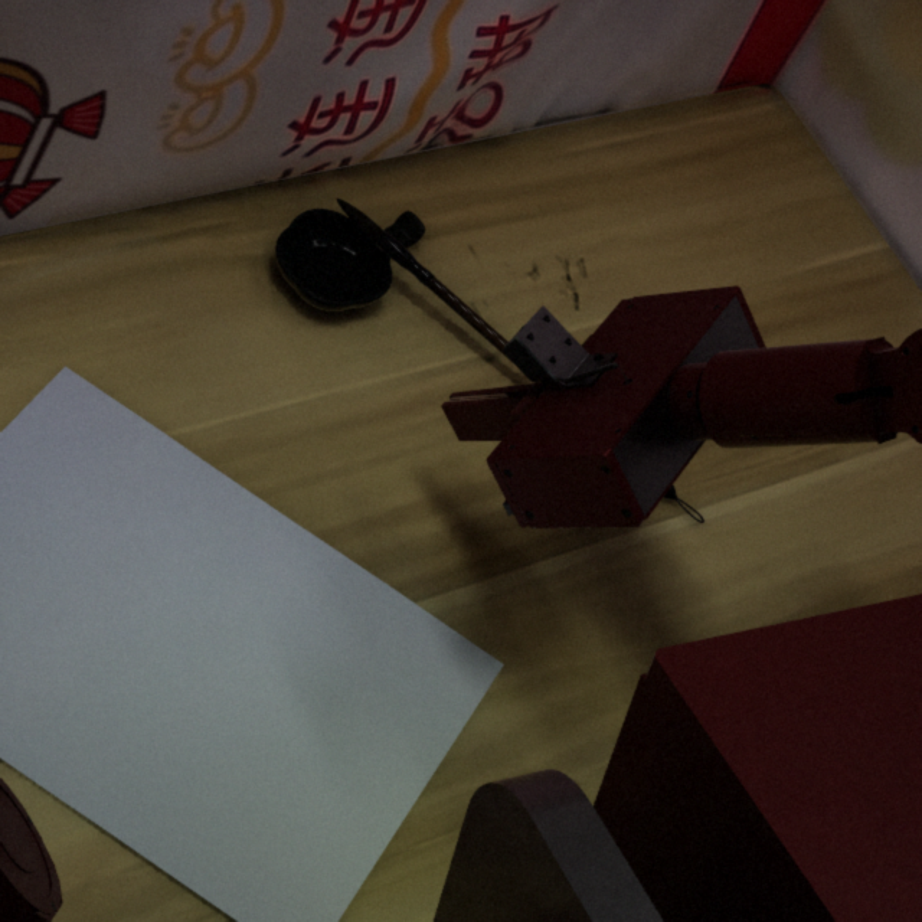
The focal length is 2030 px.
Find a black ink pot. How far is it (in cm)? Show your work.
Position in the image: (330, 249)
Opposite edges: (291, 222), (371, 303)
Size in the image = √((371 - 291)² + (303 - 222)²) = 114 px
Real size ≈ 6.9 cm
Depth = focal length · real size / size in the image = 2030 · 6.9 / 114 = 122.9 cm
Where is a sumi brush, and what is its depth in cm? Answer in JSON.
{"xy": [417, 270], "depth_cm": 118.6}
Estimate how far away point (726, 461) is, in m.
1.22
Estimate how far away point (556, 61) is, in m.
1.25
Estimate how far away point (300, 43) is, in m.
1.09
